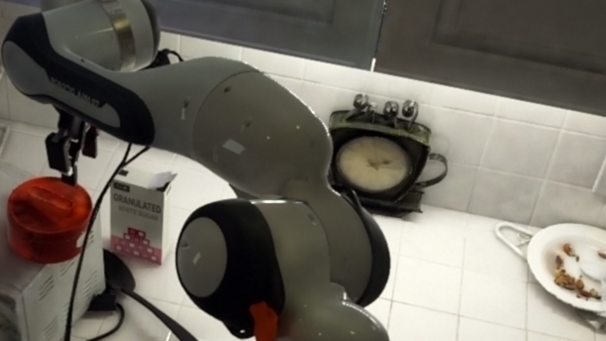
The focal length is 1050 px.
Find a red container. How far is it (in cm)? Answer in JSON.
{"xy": [48, 221], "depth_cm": 147.9}
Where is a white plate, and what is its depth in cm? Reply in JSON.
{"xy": [541, 242], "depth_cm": 183.9}
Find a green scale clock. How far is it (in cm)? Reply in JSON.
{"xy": [374, 171], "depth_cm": 186.2}
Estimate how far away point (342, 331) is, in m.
0.868
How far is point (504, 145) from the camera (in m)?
1.815
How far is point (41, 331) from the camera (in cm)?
154.7
